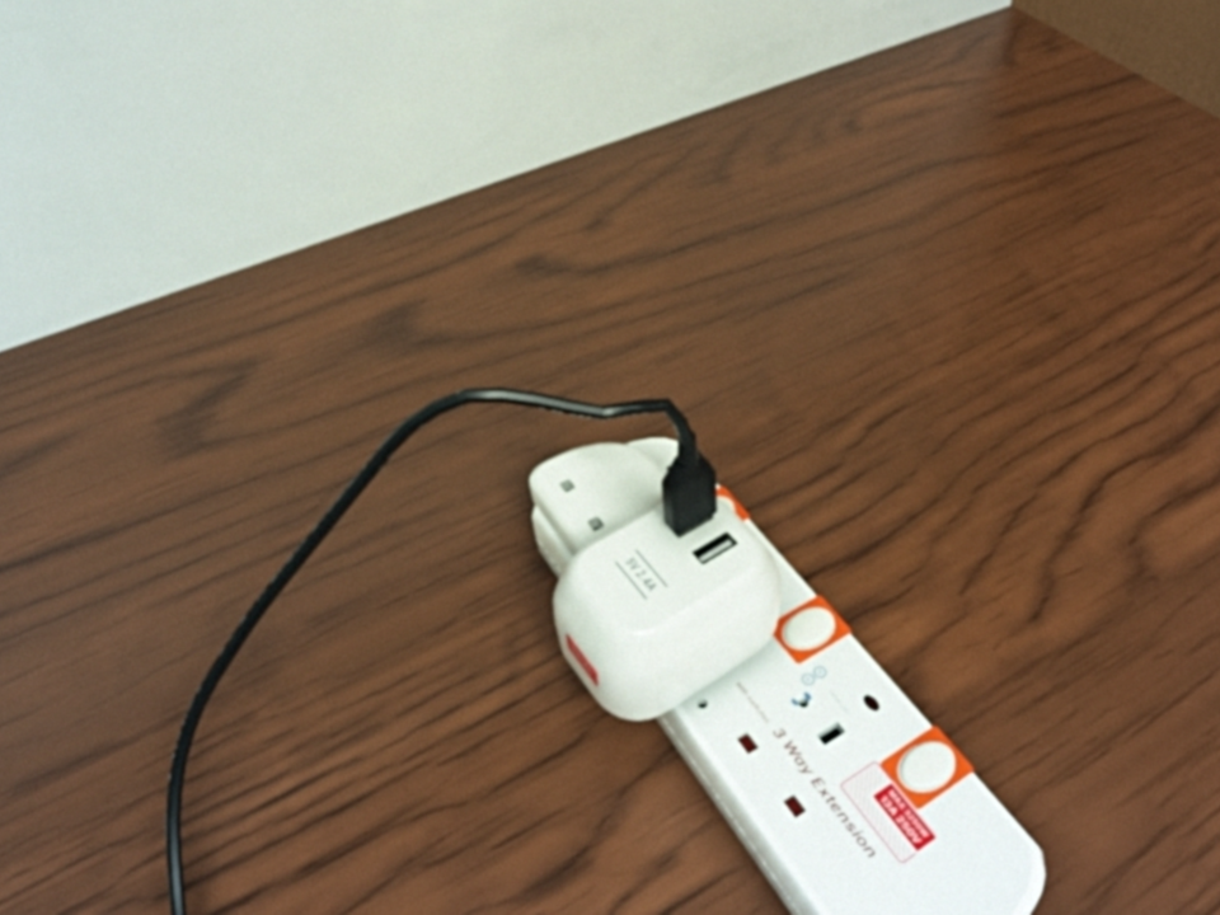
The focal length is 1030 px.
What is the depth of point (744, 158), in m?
0.549
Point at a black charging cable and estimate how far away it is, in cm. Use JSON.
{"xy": [284, 580], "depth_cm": 27.3}
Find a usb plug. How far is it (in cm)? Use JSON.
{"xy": [690, 501], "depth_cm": 29.2}
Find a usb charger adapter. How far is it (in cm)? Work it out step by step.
Location: (697, 608)
Opposite edges: (570, 665), (761, 540)
Size in pixels = sqrt((761 - 570)^2 + (665 - 540)^2) = 228 px
True size ≈ 6.7 cm
Depth = focal length * true size / size in pixels = 1030 * 6.7 / 228 = 30.3 cm
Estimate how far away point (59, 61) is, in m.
0.398
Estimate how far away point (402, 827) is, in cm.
31.3
